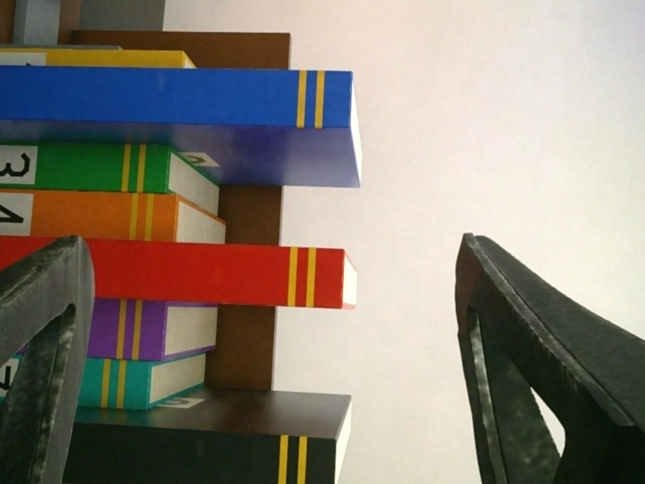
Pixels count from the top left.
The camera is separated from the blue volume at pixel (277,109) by 31.1 cm.
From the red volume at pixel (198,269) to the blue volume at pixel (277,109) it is 7.8 cm.
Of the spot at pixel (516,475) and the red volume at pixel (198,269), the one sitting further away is the red volume at pixel (198,269).
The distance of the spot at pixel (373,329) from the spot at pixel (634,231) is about 26.4 cm.
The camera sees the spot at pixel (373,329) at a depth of 67.4 cm.
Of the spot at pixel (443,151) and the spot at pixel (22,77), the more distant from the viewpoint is the spot at pixel (443,151).
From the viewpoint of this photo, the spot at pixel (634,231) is 66.8 cm away.
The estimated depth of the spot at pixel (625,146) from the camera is 68.1 cm.
